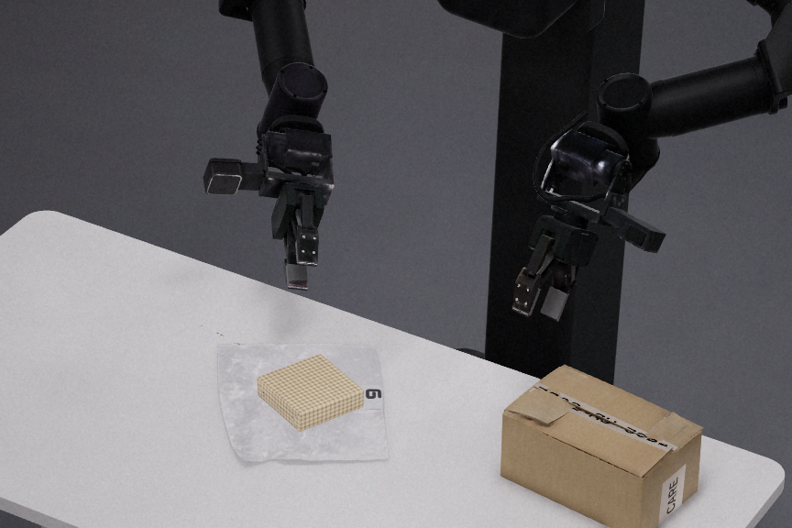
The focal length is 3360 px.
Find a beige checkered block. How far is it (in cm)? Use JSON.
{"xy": [320, 395], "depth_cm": 442.9}
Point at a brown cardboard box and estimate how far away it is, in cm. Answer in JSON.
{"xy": [566, 416], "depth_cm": 429.7}
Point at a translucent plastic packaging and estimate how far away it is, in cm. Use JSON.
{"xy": [238, 369], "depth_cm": 452.5}
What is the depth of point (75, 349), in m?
4.555
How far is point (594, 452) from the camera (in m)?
4.233
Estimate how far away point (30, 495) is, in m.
4.280
